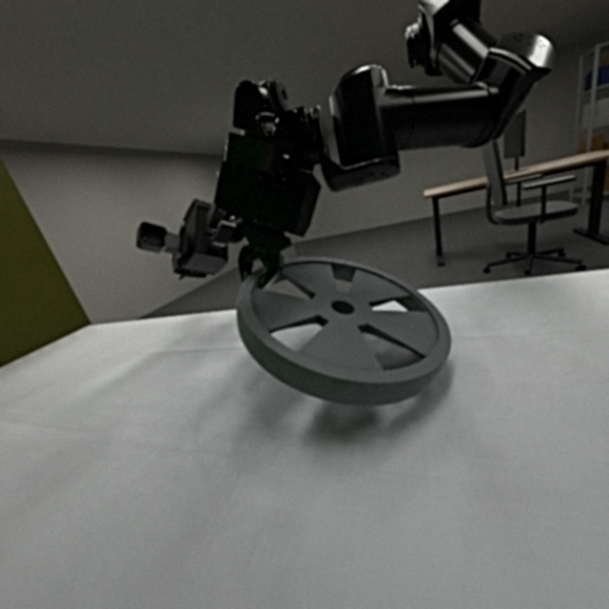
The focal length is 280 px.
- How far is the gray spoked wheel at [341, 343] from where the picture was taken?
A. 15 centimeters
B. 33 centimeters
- B.
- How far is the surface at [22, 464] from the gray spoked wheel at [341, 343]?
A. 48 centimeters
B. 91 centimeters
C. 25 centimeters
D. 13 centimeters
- A.
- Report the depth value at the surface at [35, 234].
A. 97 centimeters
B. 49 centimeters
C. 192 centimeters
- A.
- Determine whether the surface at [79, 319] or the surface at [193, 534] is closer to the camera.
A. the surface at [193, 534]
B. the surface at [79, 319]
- A.
